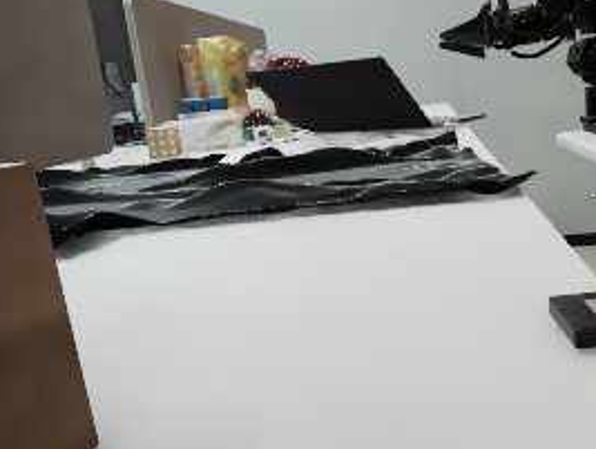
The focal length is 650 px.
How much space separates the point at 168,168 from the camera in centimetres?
103.4

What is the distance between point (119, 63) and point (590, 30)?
4.532 ft

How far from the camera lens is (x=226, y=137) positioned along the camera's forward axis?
1480 millimetres

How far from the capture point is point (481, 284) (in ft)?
1.051

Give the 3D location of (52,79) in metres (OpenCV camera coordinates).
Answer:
(-0.398, -0.238, 1.183)

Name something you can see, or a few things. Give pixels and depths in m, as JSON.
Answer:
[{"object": "laptop", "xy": [342, 97], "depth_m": 1.336}, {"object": "flat square black block", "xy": [577, 322], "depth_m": 0.232}]

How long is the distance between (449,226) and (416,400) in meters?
0.261

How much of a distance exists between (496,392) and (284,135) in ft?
4.533

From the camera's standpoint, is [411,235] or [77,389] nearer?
[77,389]

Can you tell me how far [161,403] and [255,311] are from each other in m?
0.094

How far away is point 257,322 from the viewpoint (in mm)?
313

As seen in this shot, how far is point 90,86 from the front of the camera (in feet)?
4.271

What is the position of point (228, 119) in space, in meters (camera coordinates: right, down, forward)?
(-0.143, -0.226, 1.480)

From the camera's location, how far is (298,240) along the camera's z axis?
0.477 m

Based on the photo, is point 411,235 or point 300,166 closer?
point 411,235

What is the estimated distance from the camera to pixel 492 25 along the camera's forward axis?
0.927 m

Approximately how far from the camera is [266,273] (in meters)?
0.397

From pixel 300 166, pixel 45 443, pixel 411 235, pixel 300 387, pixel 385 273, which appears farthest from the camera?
pixel 300 166
